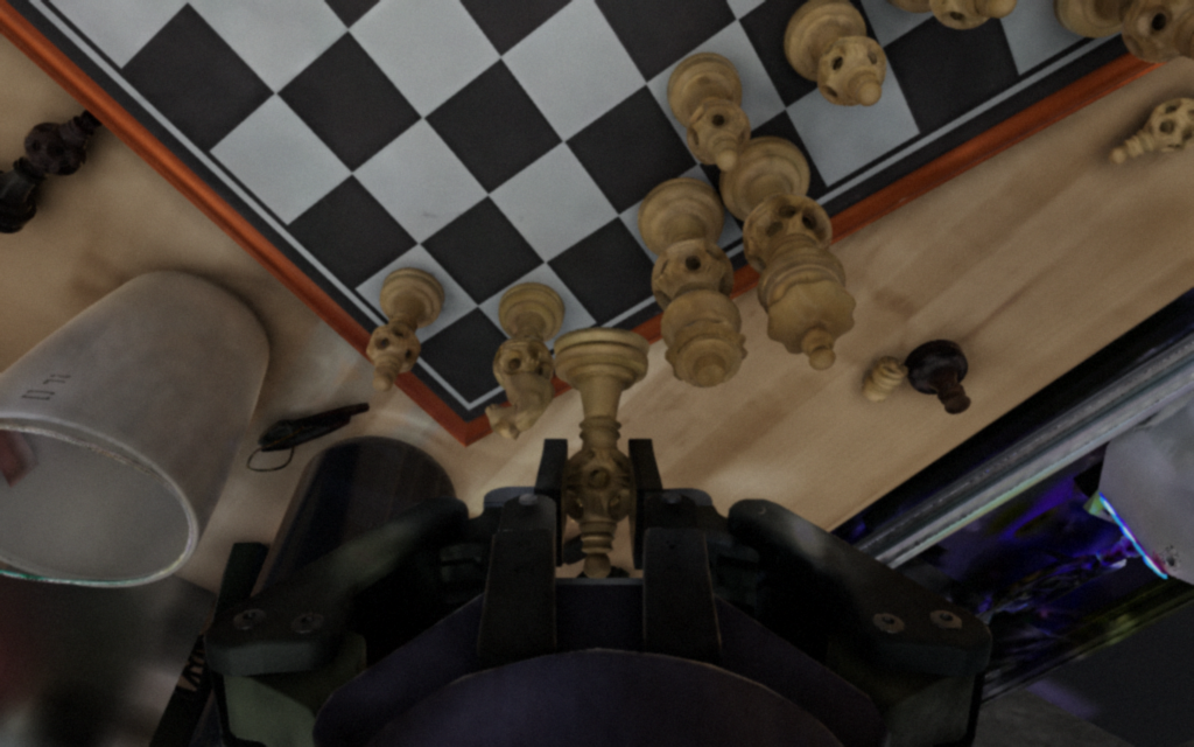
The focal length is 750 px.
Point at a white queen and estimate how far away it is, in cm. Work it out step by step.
Position in the image: (695, 276)
Endpoints: (651, 289), (733, 275)
Apparent span = √((733 - 651)² + (289 - 275)²) = 83 px
Actual span ≈ 3.0 cm
Depth = focal length × actual span / apparent span = 750 × 3.0 / 83 = 27.1 cm
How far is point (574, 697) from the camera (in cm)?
7.5
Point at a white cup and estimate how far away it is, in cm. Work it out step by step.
Position in the image: (105, 497)
Endpoints: (134, 277), (134, 585)
Apparent span = 585 - 277 = 308 px
Actual span ≈ 13.5 cm
Depth = focal length × actual span / apparent span = 750 × 13.5 / 308 = 32.9 cm
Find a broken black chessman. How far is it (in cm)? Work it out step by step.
Position in the image: (929, 362)
Endpoints: (907, 380), (965, 375)
Apparent span = √((965 - 907)² + (380 - 375)²) = 58 px
Actual span ≈ 2.9 cm
Depth = focal length × actual span / apparent span = 750 × 2.9 / 58 = 37.5 cm
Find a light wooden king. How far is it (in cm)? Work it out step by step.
Position in the image: (775, 201)
Endpoints: (751, 266), (831, 240)
Apparent span = √((831 - 751)² + (266 - 240)²) = 84 px
Actual span ≈ 2.9 cm
Depth = focal length × actual span / apparent span = 750 × 2.9 / 84 = 25.9 cm
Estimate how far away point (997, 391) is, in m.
0.41
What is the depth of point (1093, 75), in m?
0.29
